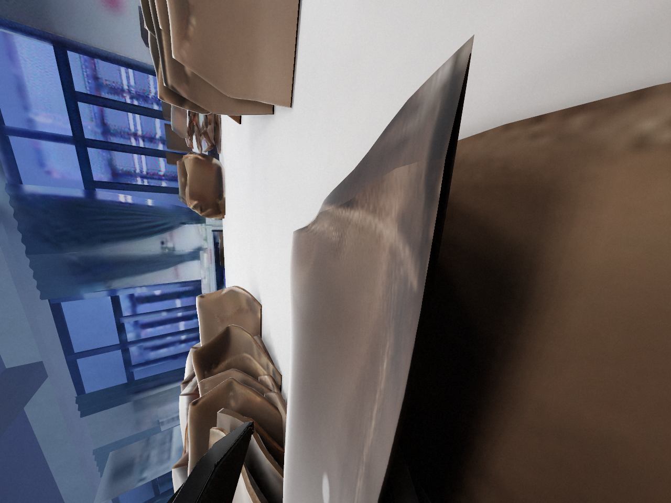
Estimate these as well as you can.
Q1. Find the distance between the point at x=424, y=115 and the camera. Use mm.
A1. 62

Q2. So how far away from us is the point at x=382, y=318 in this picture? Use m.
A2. 0.089

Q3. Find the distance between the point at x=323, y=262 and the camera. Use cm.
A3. 19.7

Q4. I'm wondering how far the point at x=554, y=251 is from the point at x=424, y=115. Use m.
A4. 0.058

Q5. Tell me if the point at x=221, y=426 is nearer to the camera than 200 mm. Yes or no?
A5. No.

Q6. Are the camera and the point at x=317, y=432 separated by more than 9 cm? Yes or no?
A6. Yes.

